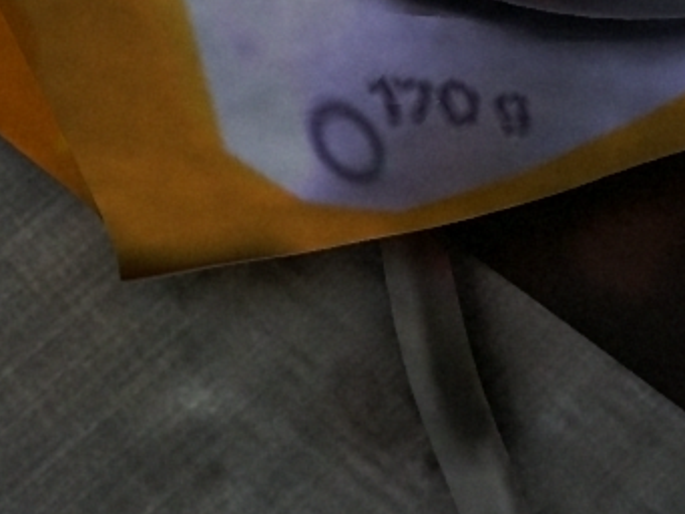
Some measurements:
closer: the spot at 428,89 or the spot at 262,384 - the spot at 428,89
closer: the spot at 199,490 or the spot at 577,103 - the spot at 577,103
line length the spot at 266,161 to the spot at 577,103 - 47 millimetres
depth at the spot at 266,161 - 90 millimetres
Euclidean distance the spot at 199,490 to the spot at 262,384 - 22 millimetres
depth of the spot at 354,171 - 92 millimetres
